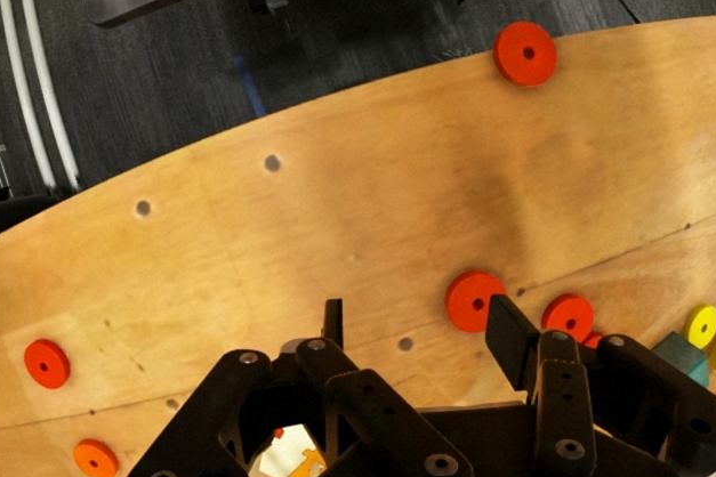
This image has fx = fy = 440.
For this image, determine the depth of the orange disc seen at (104,458). (in inches)

10.7 inches.

For this image, determine the depth of the red disc seen at (522,75). (in inches)

8.3 inches.

For this image, determine the depth of the yellow disc seen at (698,321). (in inches)

9.9 inches.

